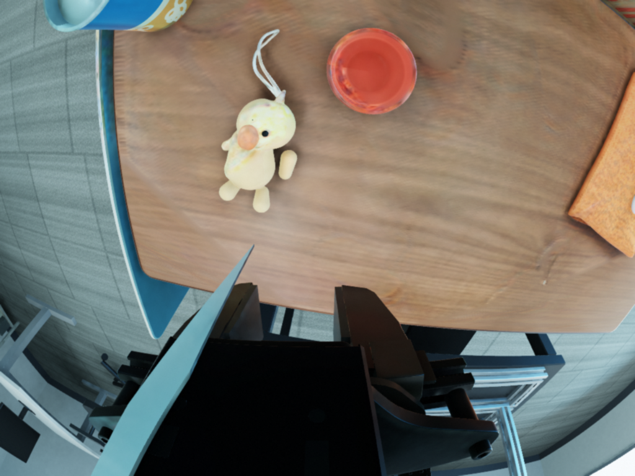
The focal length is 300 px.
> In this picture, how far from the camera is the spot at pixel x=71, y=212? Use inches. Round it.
about 44 in
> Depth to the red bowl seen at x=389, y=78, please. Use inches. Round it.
about 6 in
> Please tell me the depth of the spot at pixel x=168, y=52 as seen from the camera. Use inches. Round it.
about 6 in
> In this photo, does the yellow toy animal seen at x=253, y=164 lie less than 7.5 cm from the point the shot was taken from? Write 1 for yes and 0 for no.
0
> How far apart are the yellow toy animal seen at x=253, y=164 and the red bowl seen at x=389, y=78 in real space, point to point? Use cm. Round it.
about 10 cm
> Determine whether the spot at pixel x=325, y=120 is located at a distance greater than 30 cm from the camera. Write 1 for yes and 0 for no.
0
